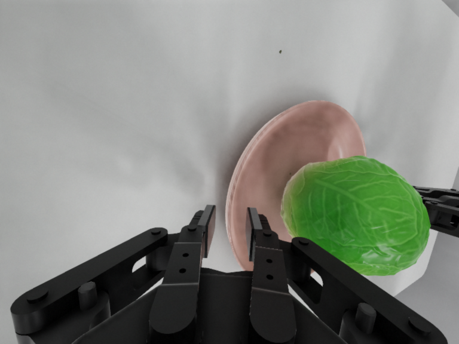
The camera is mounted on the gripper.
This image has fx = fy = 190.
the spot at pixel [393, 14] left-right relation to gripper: right
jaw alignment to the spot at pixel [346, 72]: 5.3 inches right, 5.4 inches up
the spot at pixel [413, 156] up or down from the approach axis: up
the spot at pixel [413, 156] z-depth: 14.4 inches
